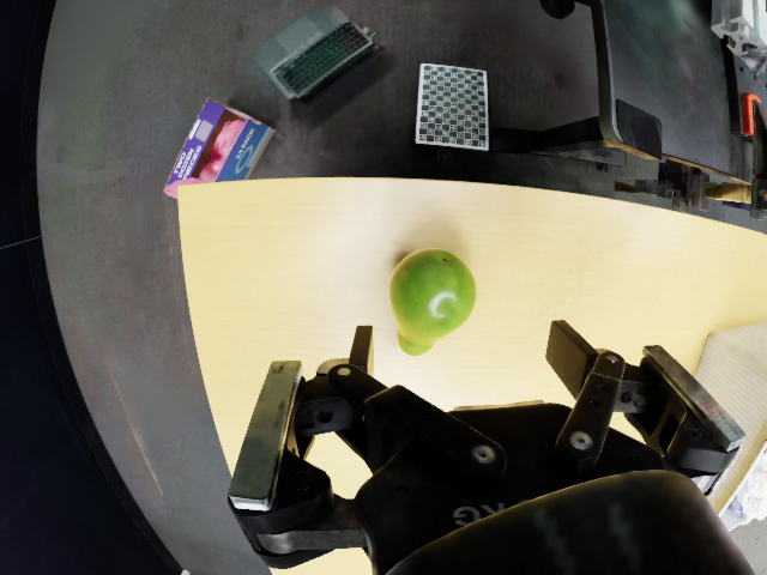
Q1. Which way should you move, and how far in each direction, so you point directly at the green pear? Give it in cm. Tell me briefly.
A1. 1.7 cm left and 0.4 cm up.

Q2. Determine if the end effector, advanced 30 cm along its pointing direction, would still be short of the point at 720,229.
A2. No.

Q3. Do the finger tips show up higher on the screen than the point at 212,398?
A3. Yes.

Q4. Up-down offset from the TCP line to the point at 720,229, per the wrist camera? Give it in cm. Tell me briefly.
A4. That's 5.4 cm up, gripper frame.

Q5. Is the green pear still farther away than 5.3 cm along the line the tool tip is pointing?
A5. Yes.

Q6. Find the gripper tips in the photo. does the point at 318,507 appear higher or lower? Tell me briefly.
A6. The point at 318,507 is lower in the photo.

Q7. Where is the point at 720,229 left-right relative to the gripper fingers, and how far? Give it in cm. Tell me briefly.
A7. Should be 35.8 cm right.

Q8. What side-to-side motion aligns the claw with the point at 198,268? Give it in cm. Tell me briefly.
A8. Best guess: 21.7 cm left.

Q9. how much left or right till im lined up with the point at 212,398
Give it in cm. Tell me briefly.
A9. Maybe 23.2 cm left.

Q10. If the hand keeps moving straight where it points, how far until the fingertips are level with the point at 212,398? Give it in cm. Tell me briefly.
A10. About 12.1 cm, forward only.

